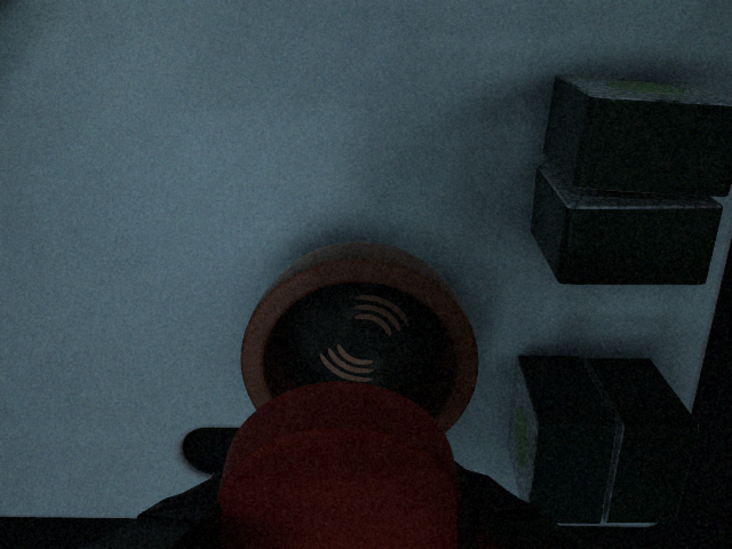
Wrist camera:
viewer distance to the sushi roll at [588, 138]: 15 cm
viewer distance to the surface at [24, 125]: 19 cm
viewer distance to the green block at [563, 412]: 19 cm
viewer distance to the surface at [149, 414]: 23 cm
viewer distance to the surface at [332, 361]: 20 cm
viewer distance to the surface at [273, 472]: 12 cm
